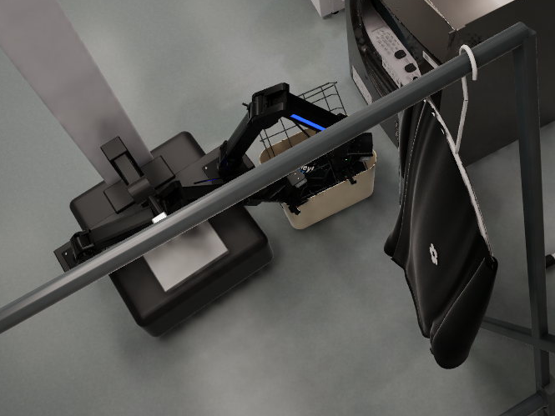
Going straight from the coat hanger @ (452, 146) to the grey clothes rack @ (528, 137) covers 13 cm.
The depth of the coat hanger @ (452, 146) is 111 cm.
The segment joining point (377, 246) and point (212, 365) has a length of 71 cm.
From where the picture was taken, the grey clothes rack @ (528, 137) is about 102 cm away.
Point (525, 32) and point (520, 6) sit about 93 cm from each other.
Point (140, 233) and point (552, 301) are 173 cm apart.
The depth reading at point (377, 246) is 236 cm.
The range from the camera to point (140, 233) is 86 cm.
